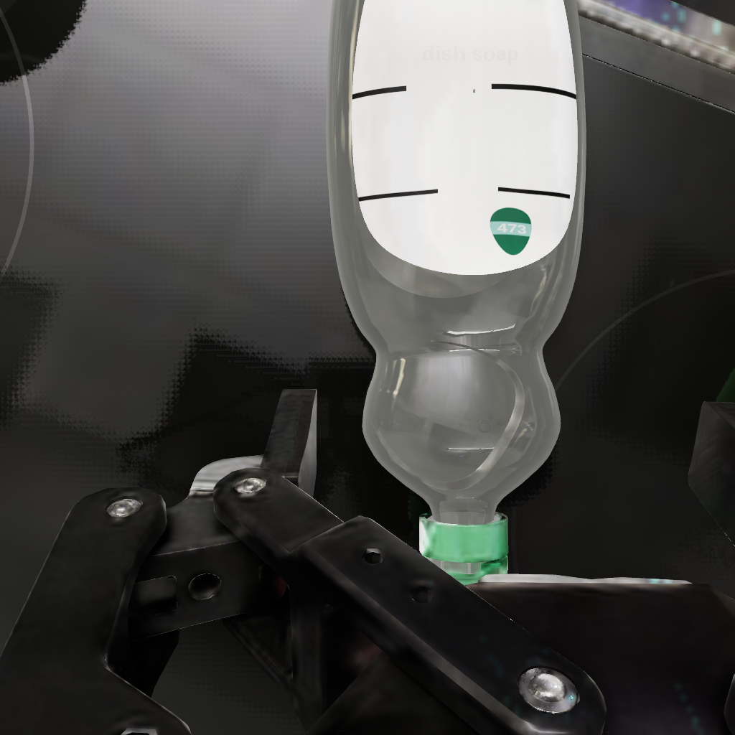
Estimate the camera's range to the spot at pixel [411, 94]. Answer in a sentence. The camera is 22.1 centimetres from the spot at pixel [411, 94].
Need the farther of the spot at pixel [107, 113] and the plastic bottle at [476, 115] from the camera. Answer in a sentence. The spot at pixel [107, 113] is further away.
Estimate the camera's range to the spot at pixel [387, 29]. Answer in a sentence. It's roughly 22.3 centimetres from the lens.
The spot at pixel [90, 229] from the plastic bottle at [476, 115], distance? Answer in a sentence. I'd say 15.2 centimetres.
For this image, determine the depth of the spot at pixel [90, 229]. Answer in a sentence. The spot at pixel [90, 229] sits about 27.2 centimetres away.
Give the depth of the spot at pixel [609, 63] relative to the camera. Tell me briefly. About 27.5 centimetres from the camera.
Give the depth of the spot at pixel [321, 59] relative to the camera. Answer in a sentence. The camera is 27.4 centimetres from the spot at pixel [321, 59].
What's the distance from my viewpoint to the spot at pixel [80, 271]? Tell me briefly. About 27.2 centimetres from the camera.
